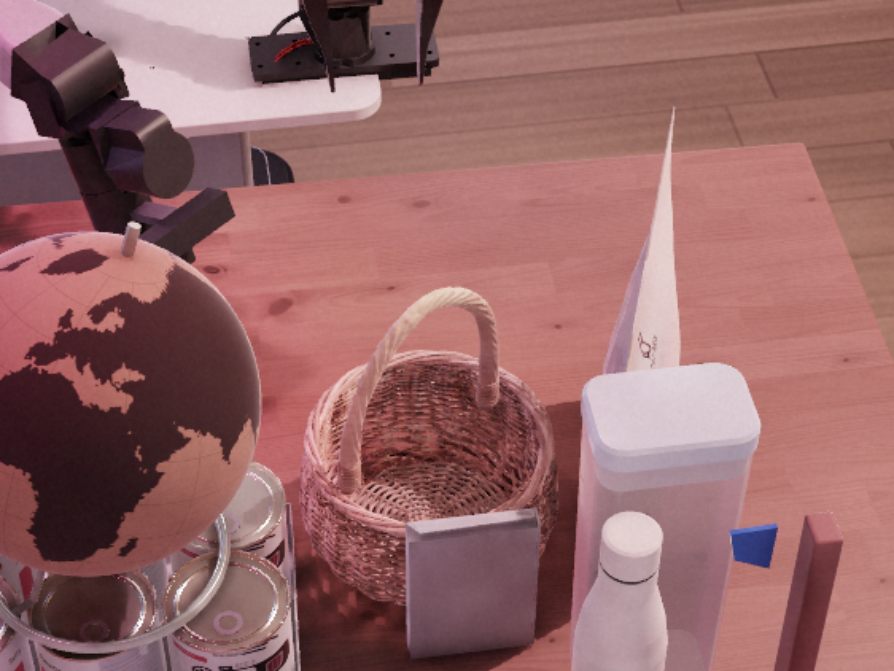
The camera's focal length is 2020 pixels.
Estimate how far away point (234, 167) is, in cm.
232.9
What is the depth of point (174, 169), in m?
1.693
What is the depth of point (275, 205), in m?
2.026
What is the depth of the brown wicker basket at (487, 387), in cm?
165.9
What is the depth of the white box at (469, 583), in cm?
158.0
